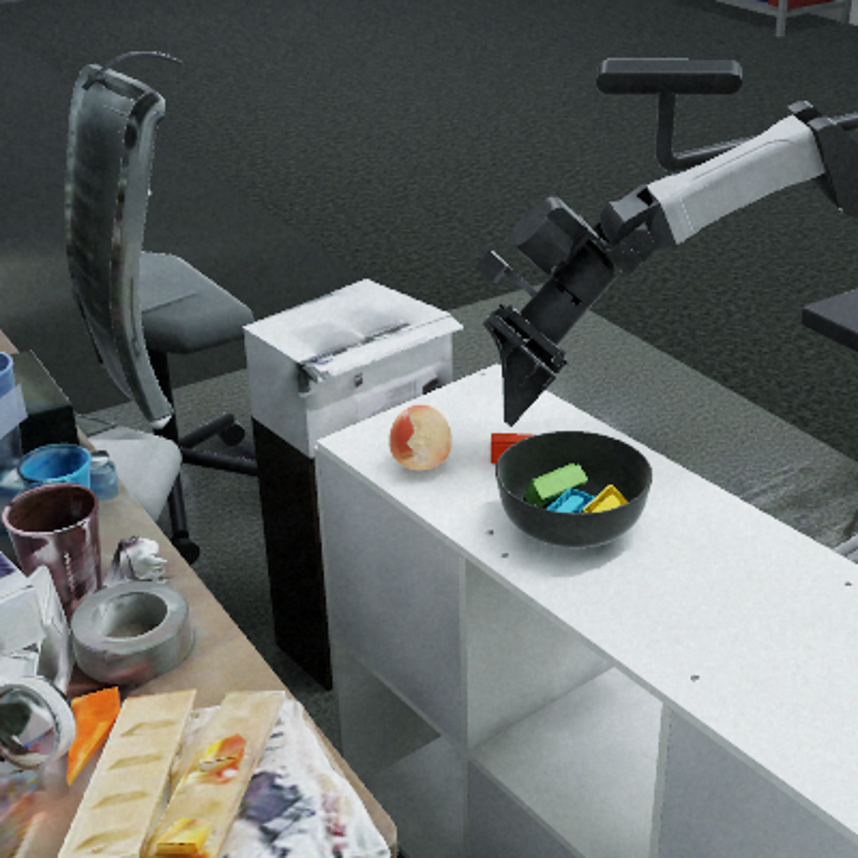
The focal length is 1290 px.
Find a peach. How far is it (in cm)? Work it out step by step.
Pixel: (410, 432)
Opposite edges: (420, 403), (420, 469)
Apparent span = 469 - 403 = 66 px
Real span ~ 7.6 cm
Depth = focal length * real span / apparent span = 1290 * 7.6 / 66 = 148.5 cm
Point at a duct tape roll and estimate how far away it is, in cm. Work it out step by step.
Pixel: (112, 668)
Opposite edges: (73, 644), (190, 620)
Apparent span = sqrt((190 - 73)**2 + (644 - 620)**2) = 119 px
Real span ~ 11.6 cm
Depth = focal length * real span / apparent span = 1290 * 11.6 / 119 = 125.7 cm
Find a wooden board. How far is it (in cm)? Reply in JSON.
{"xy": [232, 726], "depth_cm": 119.8}
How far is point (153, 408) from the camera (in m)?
2.005
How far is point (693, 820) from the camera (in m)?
1.195
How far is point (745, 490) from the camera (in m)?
2.756
